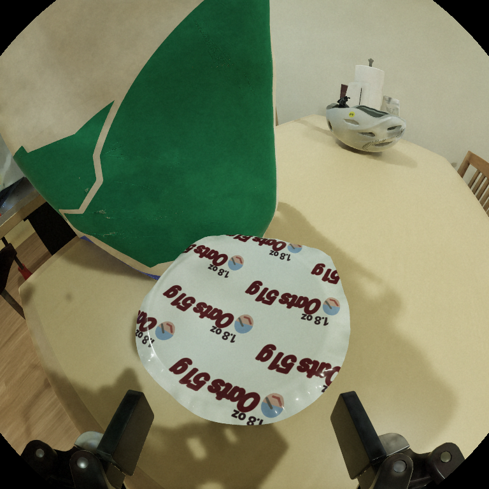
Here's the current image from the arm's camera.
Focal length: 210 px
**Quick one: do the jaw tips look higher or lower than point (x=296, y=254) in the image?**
lower

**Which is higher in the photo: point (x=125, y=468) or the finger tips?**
the finger tips

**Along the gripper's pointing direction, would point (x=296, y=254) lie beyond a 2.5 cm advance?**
yes

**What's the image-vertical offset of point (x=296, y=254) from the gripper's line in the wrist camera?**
up 6 cm

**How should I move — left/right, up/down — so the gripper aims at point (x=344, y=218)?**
right 14 cm and up 7 cm

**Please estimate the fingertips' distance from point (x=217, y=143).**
13 cm

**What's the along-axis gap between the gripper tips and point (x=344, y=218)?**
20 cm

